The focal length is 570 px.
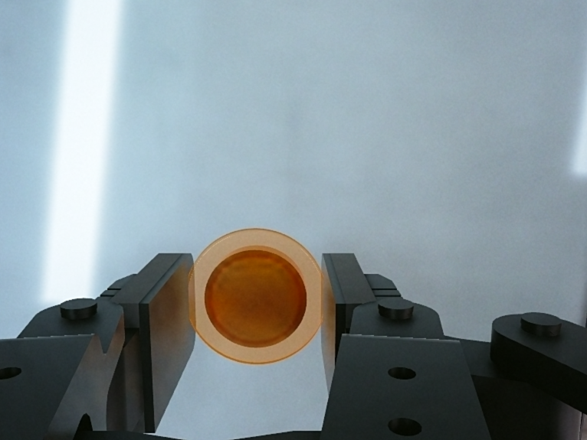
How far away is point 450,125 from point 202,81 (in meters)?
0.078

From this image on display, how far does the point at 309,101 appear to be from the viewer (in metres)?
0.176

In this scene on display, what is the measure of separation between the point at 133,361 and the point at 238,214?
0.327ft

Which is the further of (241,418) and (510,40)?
(241,418)

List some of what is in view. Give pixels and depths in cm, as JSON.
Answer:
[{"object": "small orange disc", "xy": [277, 291], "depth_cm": 11.9}]

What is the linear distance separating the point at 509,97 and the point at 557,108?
0.050ft

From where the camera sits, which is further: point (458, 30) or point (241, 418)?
point (241, 418)

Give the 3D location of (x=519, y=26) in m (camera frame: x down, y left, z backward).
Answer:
(-0.059, -0.069, -0.172)

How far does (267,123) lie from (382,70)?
39 millimetres

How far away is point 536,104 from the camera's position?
0.577 feet

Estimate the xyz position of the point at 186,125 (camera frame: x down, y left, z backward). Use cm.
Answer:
(-3.0, 3.4, -17.8)

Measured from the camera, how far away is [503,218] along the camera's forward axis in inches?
7.16

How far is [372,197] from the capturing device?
181 mm

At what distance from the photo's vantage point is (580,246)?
18.3cm

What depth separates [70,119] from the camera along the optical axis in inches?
7.01

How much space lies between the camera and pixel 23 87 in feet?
0.579

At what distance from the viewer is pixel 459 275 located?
185 mm
